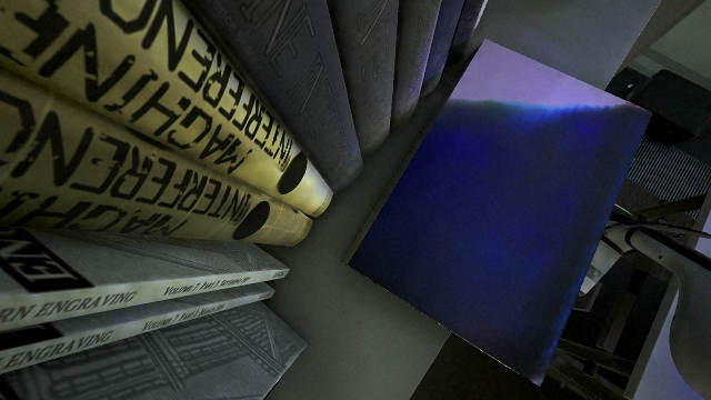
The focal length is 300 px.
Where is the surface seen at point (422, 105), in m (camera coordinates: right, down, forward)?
(0.063, -0.089, 0.283)

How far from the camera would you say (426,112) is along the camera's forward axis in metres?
0.28

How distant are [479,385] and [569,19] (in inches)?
55.21

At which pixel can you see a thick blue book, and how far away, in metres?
(557,160), 0.230 metres

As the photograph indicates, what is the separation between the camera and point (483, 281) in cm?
20.8

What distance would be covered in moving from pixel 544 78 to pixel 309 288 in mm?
257

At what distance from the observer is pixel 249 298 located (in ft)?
0.61

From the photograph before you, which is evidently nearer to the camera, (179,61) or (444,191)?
(179,61)

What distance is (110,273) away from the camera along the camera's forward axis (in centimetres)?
8.1

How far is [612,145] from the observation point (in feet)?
0.76

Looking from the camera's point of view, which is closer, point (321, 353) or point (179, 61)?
point (179, 61)

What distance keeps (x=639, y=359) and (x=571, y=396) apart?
84.1cm

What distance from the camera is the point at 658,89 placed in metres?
1.48

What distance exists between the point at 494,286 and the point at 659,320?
0.74 m

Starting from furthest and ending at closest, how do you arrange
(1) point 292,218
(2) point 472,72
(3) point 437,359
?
(3) point 437,359
(2) point 472,72
(1) point 292,218

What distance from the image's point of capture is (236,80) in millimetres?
87

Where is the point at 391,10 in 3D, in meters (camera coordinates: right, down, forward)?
(0.016, -0.083, 0.132)

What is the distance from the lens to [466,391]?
4.171 feet
